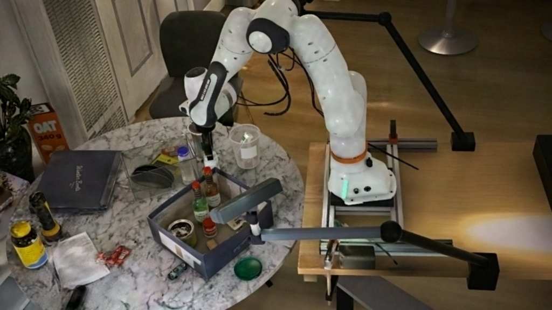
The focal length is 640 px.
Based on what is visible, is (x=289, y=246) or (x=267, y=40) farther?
(x=289, y=246)

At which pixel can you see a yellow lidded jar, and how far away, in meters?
[32,253], 2.029 meters

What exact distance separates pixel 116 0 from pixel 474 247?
2544 mm

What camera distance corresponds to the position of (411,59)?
2.21m

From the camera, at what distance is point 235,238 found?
1.98 meters

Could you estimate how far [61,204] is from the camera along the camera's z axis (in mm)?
2260

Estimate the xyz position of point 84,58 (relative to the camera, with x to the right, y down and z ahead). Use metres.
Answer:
(-0.955, -0.482, 3.168)

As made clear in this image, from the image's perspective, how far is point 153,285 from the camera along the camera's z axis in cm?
198.5

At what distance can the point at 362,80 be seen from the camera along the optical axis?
6.311 feet

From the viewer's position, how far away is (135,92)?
3970mm

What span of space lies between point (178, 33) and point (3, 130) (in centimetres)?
115.9

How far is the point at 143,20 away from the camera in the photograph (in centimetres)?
394.1

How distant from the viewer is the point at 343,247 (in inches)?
75.45

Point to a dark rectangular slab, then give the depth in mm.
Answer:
[83,191], 2314 mm

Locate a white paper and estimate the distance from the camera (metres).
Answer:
[78,267], 2.055 metres

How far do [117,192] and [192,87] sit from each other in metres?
0.54

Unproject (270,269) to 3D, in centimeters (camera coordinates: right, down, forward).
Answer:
(-1.8, 36.1, 199.7)

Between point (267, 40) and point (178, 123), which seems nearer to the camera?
point (267, 40)

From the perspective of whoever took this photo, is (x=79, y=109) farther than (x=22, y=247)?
Yes

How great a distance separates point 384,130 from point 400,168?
57.88 inches
